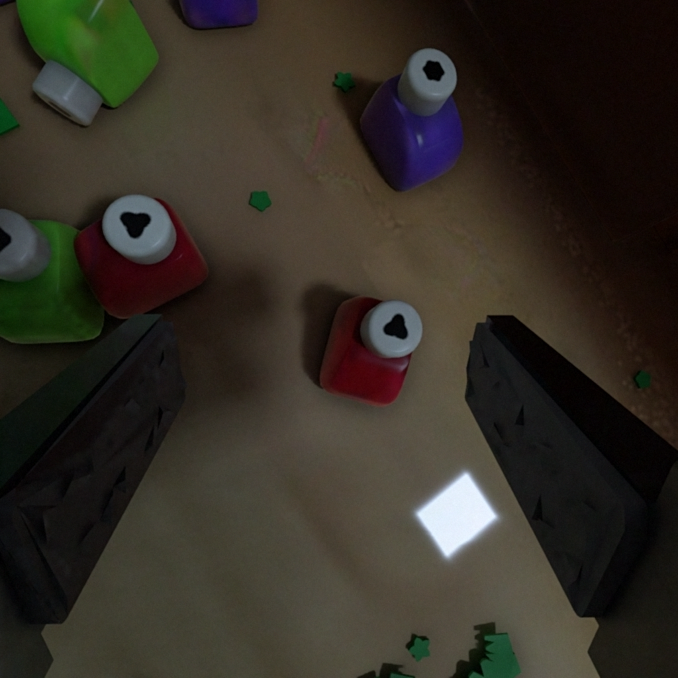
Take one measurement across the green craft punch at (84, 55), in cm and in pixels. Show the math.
Real span: about 2.9 cm
Endpoints: (45, 63), (152, 43)
Span in pixels = sqrt((152 - 45)^2 + (63 - 43)^2) = 109 px
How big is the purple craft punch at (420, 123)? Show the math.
Real span: about 3.4 cm
Endpoints: (396, 75), (444, 172)
Span in pixels = sqrt((444 - 396)^2 + (172 - 75)^2) = 108 px
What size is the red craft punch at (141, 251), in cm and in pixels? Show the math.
Real span: about 3.0 cm
Endpoints: (86, 282), (186, 226)
Span in pixels = sqrt((186 - 86)^2 + (282 - 226)^2) = 115 px
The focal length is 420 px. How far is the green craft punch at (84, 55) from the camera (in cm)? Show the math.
Depth = focal length * real span / span in pixels = 420 * 2.9 / 109 = 11.2 cm
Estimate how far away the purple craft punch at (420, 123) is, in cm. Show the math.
Depth = focal length * real span / span in pixels = 420 * 3.4 / 108 = 13.2 cm
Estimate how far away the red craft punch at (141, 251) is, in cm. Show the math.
Depth = focal length * real span / span in pixels = 420 * 3.0 / 115 = 11.0 cm
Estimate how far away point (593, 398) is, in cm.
4.8
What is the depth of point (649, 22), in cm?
13.7
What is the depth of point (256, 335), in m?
0.14
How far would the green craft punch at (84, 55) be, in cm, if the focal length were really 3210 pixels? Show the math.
Depth = focal length * real span / span in pixels = 3210 * 2.9 / 109 = 85.4 cm
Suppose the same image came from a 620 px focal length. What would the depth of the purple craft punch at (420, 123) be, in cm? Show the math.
Depth = focal length * real span / span in pixels = 620 * 3.4 / 108 = 19.5 cm
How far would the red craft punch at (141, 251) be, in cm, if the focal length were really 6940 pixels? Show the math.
Depth = focal length * real span / span in pixels = 6940 * 3.0 / 115 = 181.0 cm
